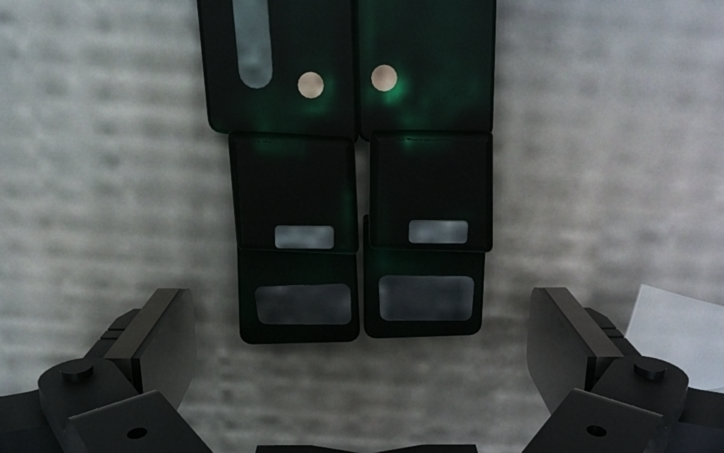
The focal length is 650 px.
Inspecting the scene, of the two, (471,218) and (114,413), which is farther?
(471,218)

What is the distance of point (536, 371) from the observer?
148 mm

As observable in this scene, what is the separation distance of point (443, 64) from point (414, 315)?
5.8 centimetres

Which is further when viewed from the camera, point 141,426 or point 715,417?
point 715,417

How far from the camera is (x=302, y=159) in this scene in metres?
0.14

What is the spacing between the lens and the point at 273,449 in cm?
9.1

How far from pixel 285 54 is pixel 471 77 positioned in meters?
0.04

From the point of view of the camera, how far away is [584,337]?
0.404 feet

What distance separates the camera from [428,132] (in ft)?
0.46

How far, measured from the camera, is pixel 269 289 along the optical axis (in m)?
0.15

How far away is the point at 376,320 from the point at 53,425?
76 mm

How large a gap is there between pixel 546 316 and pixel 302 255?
56 mm

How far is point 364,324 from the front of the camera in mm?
156

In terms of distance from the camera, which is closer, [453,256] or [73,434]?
[73,434]

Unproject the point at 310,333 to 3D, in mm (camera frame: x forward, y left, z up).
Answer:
(156, 12, -26)

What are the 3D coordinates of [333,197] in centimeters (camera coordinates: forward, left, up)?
(14.2, 0.6, 0.6)

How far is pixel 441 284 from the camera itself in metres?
0.15
